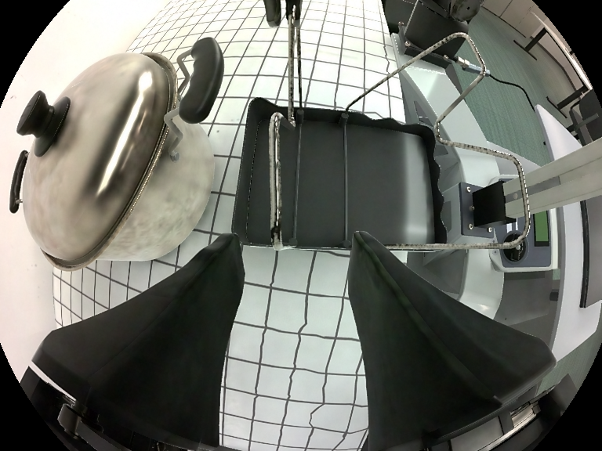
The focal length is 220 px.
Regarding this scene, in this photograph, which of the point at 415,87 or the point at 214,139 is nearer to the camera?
the point at 214,139

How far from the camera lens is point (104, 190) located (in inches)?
3.88

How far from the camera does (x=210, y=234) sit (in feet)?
0.785

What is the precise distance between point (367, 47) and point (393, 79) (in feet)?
0.282

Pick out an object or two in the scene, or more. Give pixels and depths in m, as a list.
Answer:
- dark grey rack (360,185): 0.210 m
- silver pot (178,165): 0.161 m

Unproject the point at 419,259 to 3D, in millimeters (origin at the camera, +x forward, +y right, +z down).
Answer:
(481, 287, 82)

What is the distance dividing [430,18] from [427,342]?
400mm

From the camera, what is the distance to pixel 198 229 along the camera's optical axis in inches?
9.46

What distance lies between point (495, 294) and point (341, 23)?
58.8 cm

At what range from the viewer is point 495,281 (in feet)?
0.894

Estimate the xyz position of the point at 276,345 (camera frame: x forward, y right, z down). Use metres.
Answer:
(0.224, -0.028, 0.135)

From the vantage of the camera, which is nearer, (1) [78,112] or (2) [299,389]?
(1) [78,112]

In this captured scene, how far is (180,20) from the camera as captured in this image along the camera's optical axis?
30.9 centimetres

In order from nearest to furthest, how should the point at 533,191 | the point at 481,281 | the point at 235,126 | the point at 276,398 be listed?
the point at 533,191
the point at 276,398
the point at 235,126
the point at 481,281

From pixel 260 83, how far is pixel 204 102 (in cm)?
21.8

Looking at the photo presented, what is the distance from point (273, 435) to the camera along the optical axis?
0.665 ft

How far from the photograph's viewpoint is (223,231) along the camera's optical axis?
0.240 meters

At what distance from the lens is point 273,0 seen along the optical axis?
0.065m
